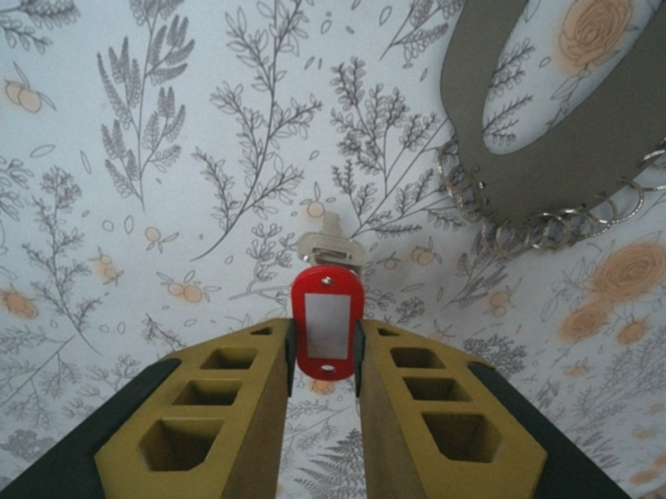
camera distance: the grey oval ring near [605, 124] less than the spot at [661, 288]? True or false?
True.
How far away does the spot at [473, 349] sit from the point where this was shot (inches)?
8.4 inches, roughly.
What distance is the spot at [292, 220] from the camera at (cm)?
Somewhere near 16.1 centimeters.
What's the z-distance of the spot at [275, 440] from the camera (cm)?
Somewhere near 7.0 centimeters.
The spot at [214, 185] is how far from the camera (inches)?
I'd estimate 5.9 inches.
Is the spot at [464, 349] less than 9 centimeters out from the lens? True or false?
False.
